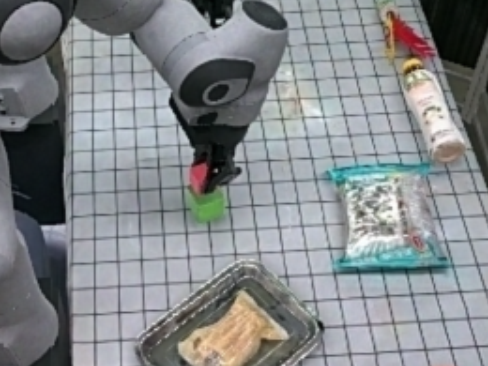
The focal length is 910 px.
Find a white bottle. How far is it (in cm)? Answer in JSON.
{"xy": [417, 77], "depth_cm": 162.5}
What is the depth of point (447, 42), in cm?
245.9
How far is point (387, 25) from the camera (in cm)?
174.6
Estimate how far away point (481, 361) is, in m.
1.350
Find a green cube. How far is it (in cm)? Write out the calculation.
Position in the image: (216, 199)
Endpoints: (188, 203), (225, 203)
Apparent size = 225 - 188 = 37 px
Real size ≈ 6.2 cm
Depth = focal length × real size / apparent size = 910 × 6.2 / 37 = 152.5 cm
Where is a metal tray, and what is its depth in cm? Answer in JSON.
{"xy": [282, 305], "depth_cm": 141.0}
